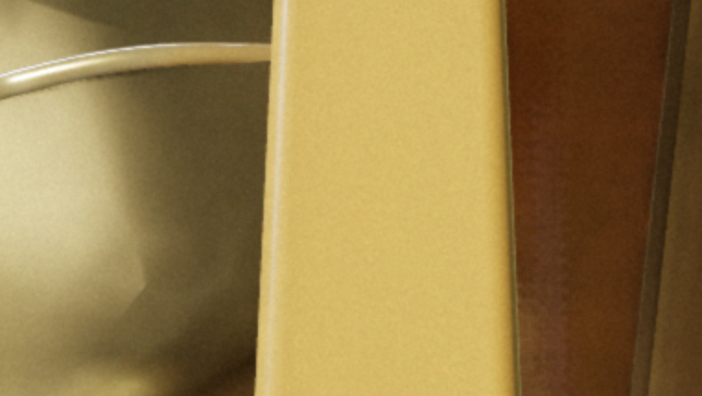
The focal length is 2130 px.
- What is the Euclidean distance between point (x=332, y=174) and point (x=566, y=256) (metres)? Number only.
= 0.435
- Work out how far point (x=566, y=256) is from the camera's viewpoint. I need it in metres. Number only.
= 0.534
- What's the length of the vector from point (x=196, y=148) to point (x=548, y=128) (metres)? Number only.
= 0.282
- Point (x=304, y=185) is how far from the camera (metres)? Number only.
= 0.103
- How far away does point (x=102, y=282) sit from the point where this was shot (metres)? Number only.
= 0.213
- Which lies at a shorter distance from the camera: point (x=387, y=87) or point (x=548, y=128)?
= point (x=387, y=87)
